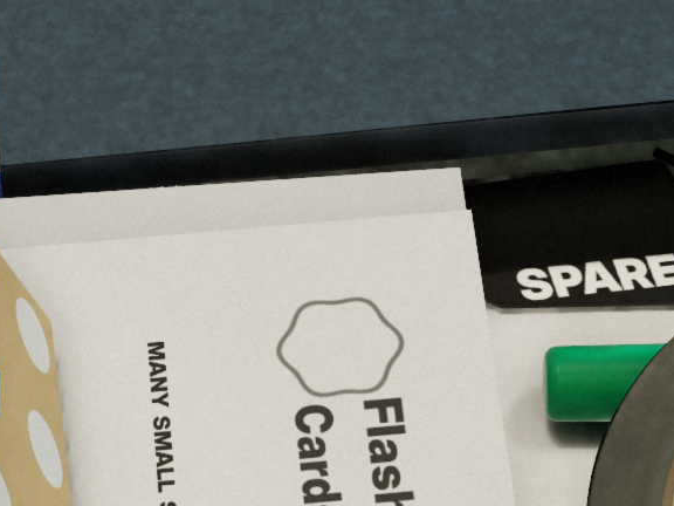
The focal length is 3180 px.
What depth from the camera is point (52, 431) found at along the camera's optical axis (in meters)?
0.413

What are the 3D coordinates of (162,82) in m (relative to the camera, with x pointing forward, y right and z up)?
(0.467, -0.026, 0.025)

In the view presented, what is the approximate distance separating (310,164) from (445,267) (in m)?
0.034

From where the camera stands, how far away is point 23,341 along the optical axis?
414 millimetres

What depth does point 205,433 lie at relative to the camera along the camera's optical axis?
427 mm

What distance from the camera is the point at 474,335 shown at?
436mm

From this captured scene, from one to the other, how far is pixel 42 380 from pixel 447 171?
73mm

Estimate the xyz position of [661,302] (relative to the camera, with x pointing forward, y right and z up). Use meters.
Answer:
(0.481, 0.049, -0.008)

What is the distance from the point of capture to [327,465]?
424 millimetres

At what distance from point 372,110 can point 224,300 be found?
43mm

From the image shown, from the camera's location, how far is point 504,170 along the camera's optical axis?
0.493 m

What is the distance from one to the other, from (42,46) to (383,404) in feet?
0.270

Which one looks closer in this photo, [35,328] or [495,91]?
[35,328]

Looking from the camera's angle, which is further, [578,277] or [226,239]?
[578,277]

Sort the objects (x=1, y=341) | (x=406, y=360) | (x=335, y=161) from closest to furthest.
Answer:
(x=1, y=341) → (x=406, y=360) → (x=335, y=161)

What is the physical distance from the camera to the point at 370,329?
17.19 inches

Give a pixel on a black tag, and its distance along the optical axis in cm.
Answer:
(638, 255), 48.6 cm

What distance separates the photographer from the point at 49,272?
0.443 metres
